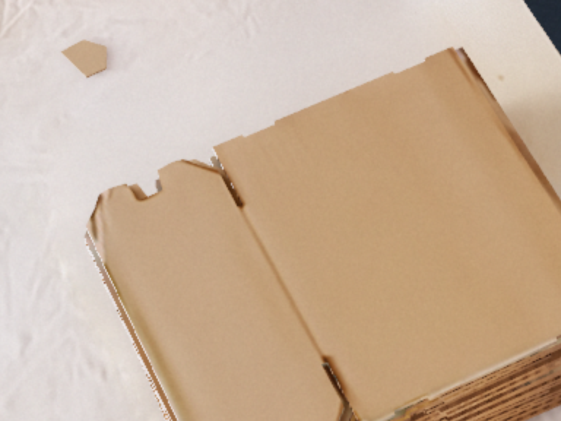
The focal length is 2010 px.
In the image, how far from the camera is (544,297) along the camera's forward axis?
4.242ft

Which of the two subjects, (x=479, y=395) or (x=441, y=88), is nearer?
(x=479, y=395)

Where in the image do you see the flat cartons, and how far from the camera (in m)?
(452,220), 1.331 m

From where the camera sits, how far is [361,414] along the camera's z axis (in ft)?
4.13

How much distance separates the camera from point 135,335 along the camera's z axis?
4.329 ft

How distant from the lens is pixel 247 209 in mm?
1350

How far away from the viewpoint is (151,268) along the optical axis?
1332 millimetres

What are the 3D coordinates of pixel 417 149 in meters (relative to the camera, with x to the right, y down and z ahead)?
(0.093, -0.041, 1.364)

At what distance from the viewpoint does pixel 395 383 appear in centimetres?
126.9

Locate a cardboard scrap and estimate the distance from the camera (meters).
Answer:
[86,57], 1.523 meters

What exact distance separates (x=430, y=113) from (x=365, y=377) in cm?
20.9

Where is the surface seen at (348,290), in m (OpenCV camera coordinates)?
(0.044, 0.052, 1.309)

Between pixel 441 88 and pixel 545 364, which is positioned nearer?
pixel 545 364

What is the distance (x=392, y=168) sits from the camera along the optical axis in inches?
53.44

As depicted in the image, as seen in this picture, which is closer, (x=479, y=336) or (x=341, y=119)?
(x=479, y=336)

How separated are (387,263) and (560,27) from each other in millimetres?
808

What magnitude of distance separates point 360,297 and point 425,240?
0.199ft

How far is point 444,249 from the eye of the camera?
131.9 cm

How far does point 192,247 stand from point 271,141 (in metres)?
0.10
